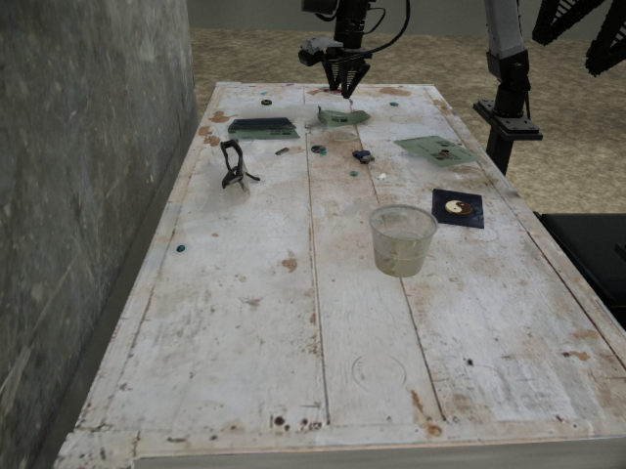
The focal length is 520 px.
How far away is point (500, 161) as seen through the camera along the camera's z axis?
1216 millimetres

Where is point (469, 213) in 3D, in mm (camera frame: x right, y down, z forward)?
(243, -33, 809)

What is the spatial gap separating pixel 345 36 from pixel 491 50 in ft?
1.069

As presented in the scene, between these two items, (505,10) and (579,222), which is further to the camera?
(579,222)

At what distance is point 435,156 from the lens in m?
0.996

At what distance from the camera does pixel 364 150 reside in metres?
0.996

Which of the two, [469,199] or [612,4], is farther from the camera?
[469,199]

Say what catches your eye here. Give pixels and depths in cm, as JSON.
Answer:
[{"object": "curled green sandpaper", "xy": [362, 114], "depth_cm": 117.1}, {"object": "folded green sandpaper", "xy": [243, 130], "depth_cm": 109.4}, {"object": "flat green sandpaper sheet", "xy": [421, 145], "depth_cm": 104.6}]

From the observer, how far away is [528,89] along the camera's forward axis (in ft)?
3.637

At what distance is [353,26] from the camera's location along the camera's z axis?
1.009 m

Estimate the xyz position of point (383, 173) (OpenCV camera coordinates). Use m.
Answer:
(0.126, -0.109, 0.925)

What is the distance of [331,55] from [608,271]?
2.247 ft

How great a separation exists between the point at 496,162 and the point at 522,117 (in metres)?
0.116

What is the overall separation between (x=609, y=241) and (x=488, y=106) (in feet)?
1.317

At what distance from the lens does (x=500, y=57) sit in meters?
1.075

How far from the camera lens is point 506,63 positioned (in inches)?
42.55

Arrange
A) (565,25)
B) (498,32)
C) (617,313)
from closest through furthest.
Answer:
(565,25) < (617,313) < (498,32)

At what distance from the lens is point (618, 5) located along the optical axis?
369 mm
